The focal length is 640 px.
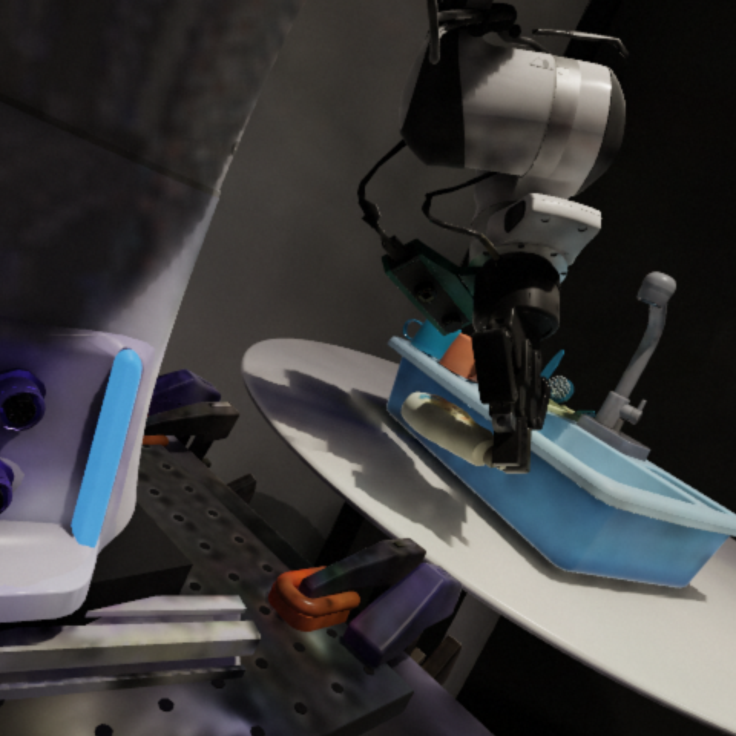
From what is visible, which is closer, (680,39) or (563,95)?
(563,95)

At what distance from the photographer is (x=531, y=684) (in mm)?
1647

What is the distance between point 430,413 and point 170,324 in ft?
1.052

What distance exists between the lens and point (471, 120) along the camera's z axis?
0.496m

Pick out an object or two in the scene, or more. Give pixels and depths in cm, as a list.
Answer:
- blue toy sink [607, 474]: 73.9 cm

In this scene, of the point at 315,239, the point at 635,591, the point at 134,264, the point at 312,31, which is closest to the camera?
the point at 134,264

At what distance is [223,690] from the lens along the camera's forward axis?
9.82 inches

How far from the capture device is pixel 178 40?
18.9cm

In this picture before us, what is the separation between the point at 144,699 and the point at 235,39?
0.751ft

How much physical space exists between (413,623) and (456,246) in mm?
1487

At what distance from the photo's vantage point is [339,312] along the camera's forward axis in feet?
5.101

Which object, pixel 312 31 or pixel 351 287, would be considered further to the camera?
pixel 351 287

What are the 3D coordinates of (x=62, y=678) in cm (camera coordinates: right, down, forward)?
(-10.5, 10.7, 21.9)

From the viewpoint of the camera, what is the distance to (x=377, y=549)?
0.354 m

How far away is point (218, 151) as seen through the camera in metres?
0.223

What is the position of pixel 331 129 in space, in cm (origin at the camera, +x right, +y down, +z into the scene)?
(-7.5, -49.5, 131.8)

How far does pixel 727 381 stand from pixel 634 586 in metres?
1.009

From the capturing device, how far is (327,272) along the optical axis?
147.6cm
